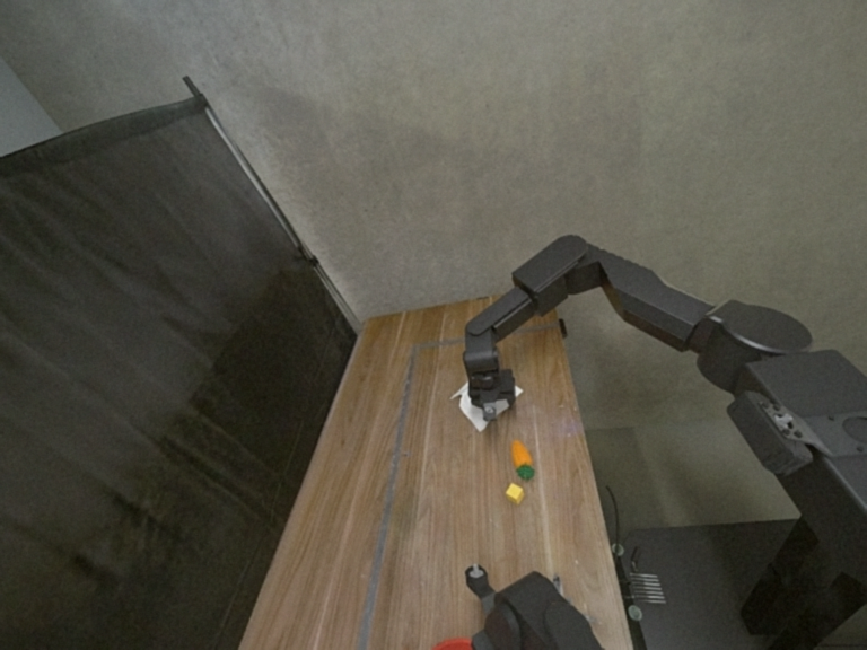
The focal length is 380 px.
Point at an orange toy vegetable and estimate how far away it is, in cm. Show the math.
Pixel: (520, 457)
Edges: (515, 440), (529, 480)
Apparent span = √((529 - 515)² + (480 - 440)²) = 42 px
Actual span ≈ 9.6 cm
Distance = focal length · actual span / apparent span = 380 · 9.6 / 42 = 86.9 cm
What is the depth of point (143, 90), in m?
1.127
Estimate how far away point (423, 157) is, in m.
1.159
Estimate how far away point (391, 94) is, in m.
1.064
